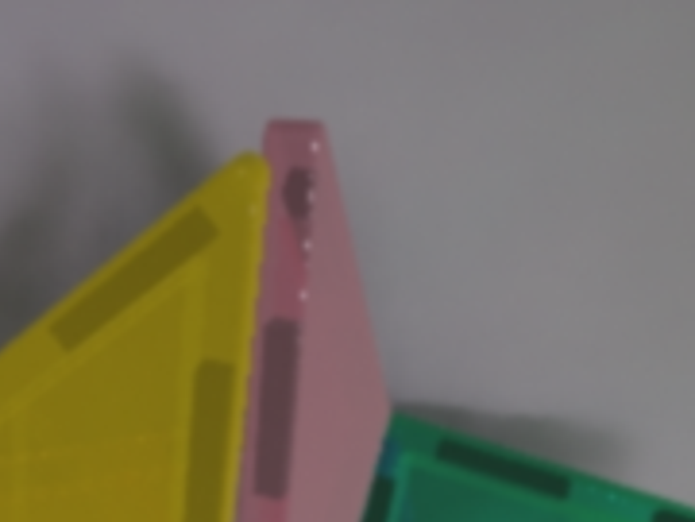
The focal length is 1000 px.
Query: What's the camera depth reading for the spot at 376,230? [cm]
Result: 15.6 centimetres.
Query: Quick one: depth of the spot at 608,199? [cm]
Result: 18.1 centimetres.
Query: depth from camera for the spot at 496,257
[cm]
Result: 17.1 centimetres.
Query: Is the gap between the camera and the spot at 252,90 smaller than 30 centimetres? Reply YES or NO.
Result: YES.
